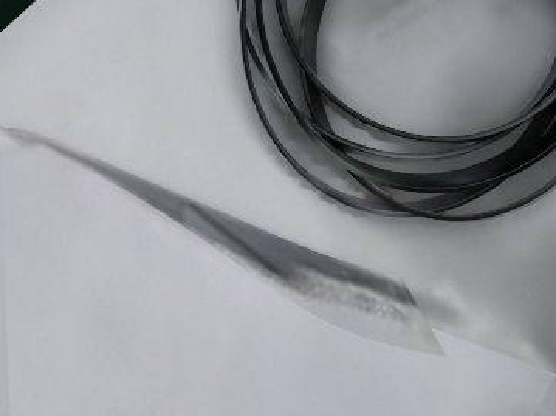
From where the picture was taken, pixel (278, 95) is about 465 mm away.
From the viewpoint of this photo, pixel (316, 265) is 487 mm away.
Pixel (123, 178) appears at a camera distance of 489 mm.
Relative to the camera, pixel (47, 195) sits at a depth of 490 mm.
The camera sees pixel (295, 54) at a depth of 476 mm.
